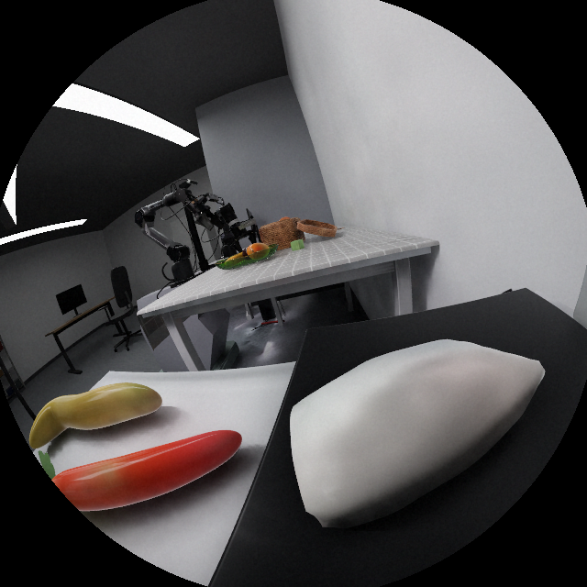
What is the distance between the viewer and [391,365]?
0.07 m

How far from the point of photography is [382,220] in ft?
2.35

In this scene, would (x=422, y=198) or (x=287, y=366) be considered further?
(x=422, y=198)

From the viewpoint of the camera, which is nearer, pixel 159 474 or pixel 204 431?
pixel 159 474

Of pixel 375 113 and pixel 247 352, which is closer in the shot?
pixel 375 113

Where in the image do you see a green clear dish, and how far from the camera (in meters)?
(233, 261), 0.646 meters

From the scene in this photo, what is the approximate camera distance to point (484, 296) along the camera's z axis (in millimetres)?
256

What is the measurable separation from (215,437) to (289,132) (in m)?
2.70

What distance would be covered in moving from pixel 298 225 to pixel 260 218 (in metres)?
1.63

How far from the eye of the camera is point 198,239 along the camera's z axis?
3.667 ft

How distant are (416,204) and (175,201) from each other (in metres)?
0.89

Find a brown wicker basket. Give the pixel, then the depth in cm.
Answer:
(285,230), 86.7 cm

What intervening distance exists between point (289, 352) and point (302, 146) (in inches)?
85.92

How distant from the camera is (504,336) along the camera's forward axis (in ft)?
0.28

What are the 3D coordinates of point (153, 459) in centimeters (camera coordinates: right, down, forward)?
(-7.2, 8.5, 6.7)

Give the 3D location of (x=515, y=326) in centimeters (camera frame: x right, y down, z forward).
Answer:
(15.8, 2.3, 8.8)

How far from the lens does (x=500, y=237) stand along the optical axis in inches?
7.53

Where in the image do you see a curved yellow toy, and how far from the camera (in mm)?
(97,414), 101 mm

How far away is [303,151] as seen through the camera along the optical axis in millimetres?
2029

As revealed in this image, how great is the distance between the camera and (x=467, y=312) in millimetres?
128
